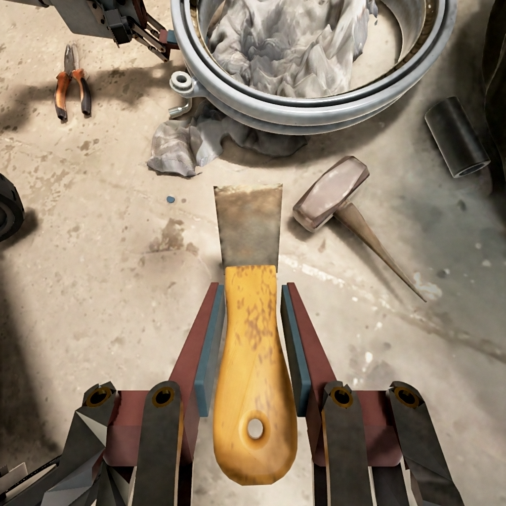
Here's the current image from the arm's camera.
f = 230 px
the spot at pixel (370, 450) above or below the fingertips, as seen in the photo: below
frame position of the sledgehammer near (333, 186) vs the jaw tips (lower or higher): higher
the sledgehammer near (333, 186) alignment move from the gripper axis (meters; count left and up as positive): (-0.096, 0.036)
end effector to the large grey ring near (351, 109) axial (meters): 0.189
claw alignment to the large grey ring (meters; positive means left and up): (-0.109, 0.116)
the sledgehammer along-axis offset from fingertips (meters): 0.171
